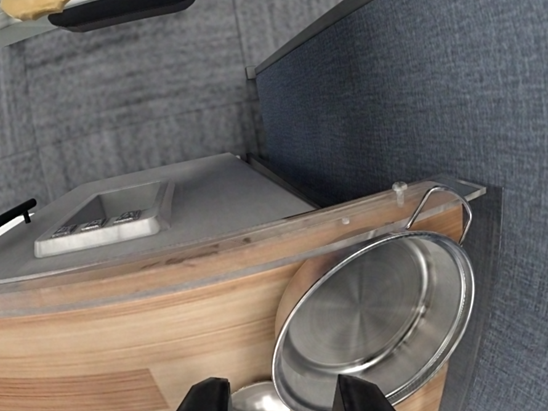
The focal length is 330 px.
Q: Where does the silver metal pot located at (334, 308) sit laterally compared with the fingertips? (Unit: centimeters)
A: 2.5 cm to the right
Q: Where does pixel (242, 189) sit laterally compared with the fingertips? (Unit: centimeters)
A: 3.2 cm to the left
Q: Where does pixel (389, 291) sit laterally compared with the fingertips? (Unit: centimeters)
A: 5.4 cm to the right
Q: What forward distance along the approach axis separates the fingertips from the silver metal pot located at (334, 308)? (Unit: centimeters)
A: 5.1 cm
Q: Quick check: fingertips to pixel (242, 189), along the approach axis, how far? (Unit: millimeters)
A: 240 mm
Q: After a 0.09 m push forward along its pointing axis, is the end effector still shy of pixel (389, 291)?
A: no
